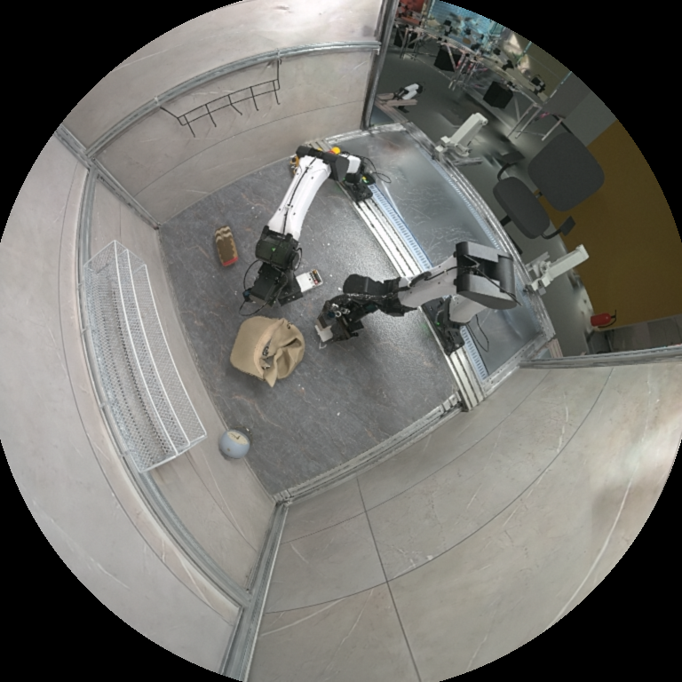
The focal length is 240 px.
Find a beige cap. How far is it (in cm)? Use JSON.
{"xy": [266, 347], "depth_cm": 70.7}
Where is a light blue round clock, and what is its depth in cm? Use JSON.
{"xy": [239, 443], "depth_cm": 59.5}
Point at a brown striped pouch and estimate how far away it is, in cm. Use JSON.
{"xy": [225, 237], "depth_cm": 71.0}
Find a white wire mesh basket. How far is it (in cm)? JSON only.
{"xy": [177, 453], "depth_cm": 28.5}
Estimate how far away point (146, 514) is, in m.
0.242
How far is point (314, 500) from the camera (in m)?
0.689
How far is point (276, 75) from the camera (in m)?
0.430
